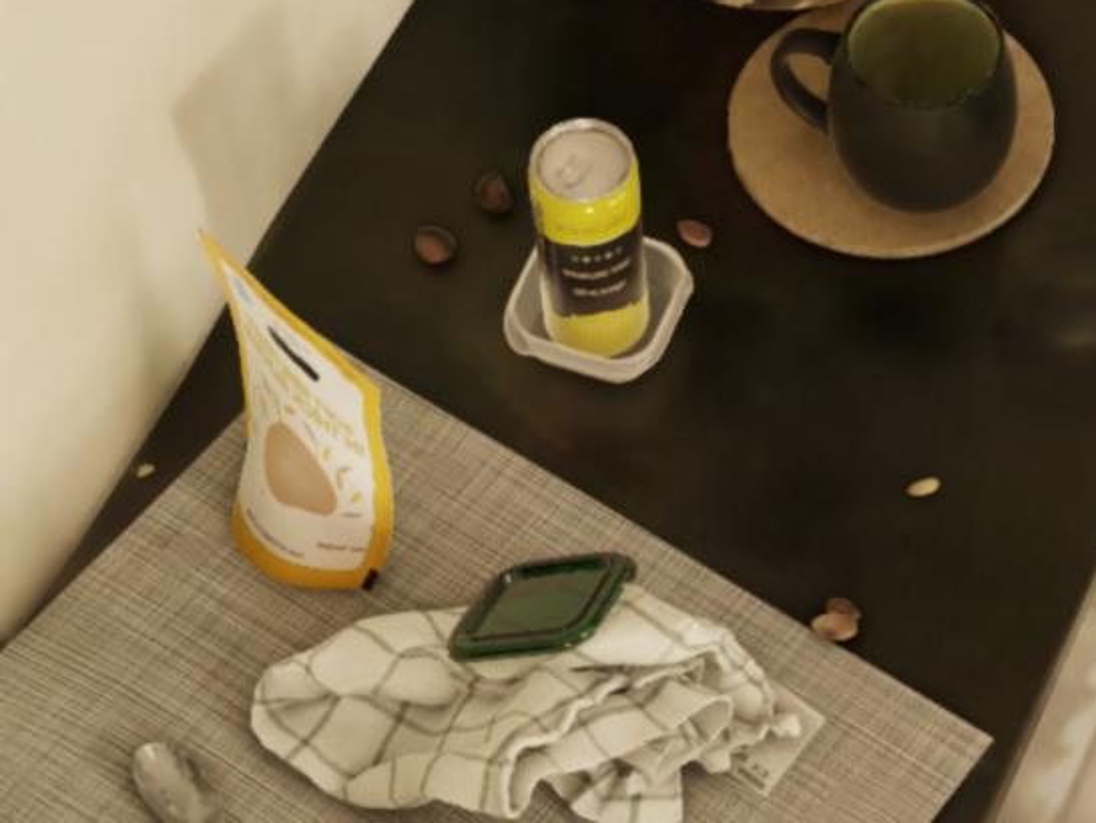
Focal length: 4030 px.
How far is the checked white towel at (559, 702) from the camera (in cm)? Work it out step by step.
Real span ≈ 26.4 cm
Opposite edges: (252, 702), (772, 702)
Span in the image = 772 − 252 = 520 px
Distance = focal length × real span ÷ span in the image = 4030 × 26.4 ÷ 520 = 204.6 cm
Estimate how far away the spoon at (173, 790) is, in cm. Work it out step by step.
Real span ≈ 3.1 cm
Opposite edges: (153, 808), (200, 769)
Span in the image = √((200 − 153)² + (808 − 769)²) = 61 px
Distance = focal length × real span ÷ span in the image = 4030 × 3.1 ÷ 61 = 204.8 cm
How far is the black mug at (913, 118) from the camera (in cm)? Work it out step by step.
Real span ≈ 12.3 cm
Opposite edges: (864, 2), (953, 209)
Span in the image = √((953 − 864)² + (209 − 2)²) = 225 px
Distance = focal length × real span ÷ span in the image = 4030 × 12.3 ÷ 225 = 220.3 cm
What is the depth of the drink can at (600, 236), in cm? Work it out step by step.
Real span ≈ 5.6 cm
Opposite edges: (536, 243), (642, 232)
Span in the image = √((642 − 536)² + (243 − 232)²) = 107 px
Distance = focal length × real span ÷ span in the image = 4030 × 5.6 ÷ 107 = 210.9 cm
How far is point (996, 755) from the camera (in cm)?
203.4
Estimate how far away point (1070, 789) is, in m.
2.860
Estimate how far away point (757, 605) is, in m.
2.089
